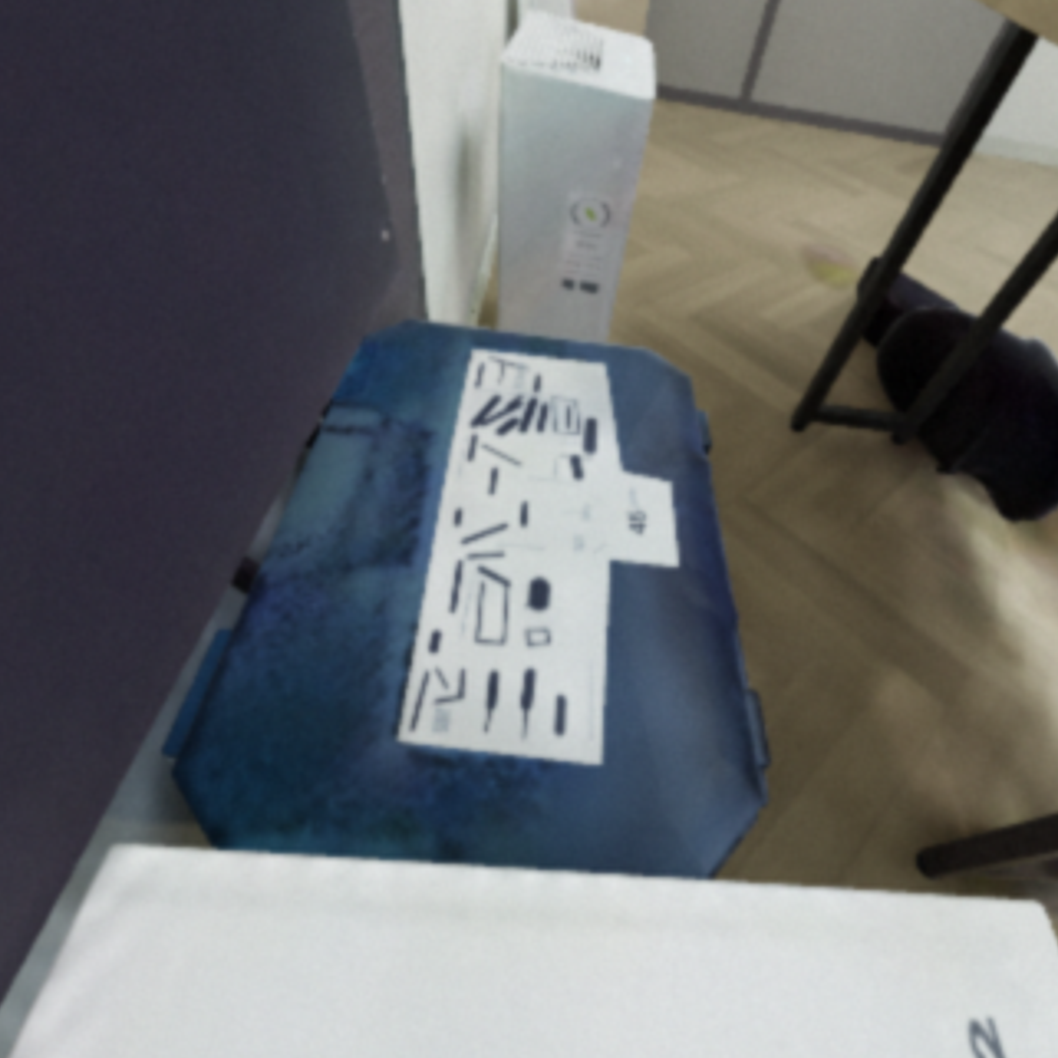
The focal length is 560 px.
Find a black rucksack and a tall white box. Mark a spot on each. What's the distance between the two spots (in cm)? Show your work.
Black rucksack: at (1039, 423), depth ≈ 100.7 cm
Tall white box: at (545, 133), depth ≈ 81.0 cm
Offset in the image plane ≈ 96.0 cm
Depth offset = 100.7 - 81.0 = 19.7 cm
Total distance = sqrt(offset in the image plane^2 + depth offset^2) = sqrt(96.0^2 + 19.7^2) = 98.0 cm
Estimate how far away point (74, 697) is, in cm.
13.8
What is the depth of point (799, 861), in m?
0.67
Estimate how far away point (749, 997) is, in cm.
14.3
